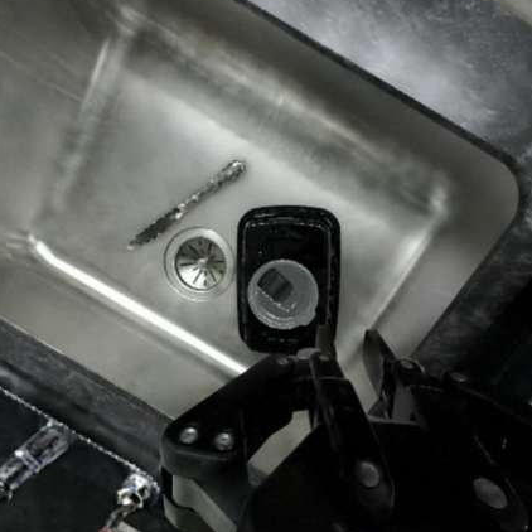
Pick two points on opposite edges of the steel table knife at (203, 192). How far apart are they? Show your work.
Actual size ≈ 22.2 cm
Endpoints: (131, 249), (244, 161)
Apparent size = √((244 − 131)² + (249 − 161)²) = 143 px
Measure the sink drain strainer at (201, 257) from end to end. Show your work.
Actual size ≈ 8.2 cm
Endpoints: (201, 237), (201, 288)
Apparent size = 288 − 237 = 51 px
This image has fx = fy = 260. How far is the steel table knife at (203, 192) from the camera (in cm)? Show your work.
Distance from the camera = focal length × actual size / apparent size = 260 × 22.2 / 143 = 40.4 cm
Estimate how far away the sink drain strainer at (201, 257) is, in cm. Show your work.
Distance from the camera = focal length × actual size / apparent size = 260 × 8.2 / 51 = 41.8 cm
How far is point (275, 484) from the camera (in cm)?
6.2
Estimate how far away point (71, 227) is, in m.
0.41
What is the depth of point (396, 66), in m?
0.21
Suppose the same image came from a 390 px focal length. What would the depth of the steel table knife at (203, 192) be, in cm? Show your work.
Distance from the camera = focal length × actual size / apparent size = 390 × 22.2 / 143 = 60.5 cm
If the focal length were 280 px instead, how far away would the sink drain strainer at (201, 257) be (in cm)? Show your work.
Distance from the camera = focal length × actual size / apparent size = 280 × 8.2 / 51 = 45.0 cm
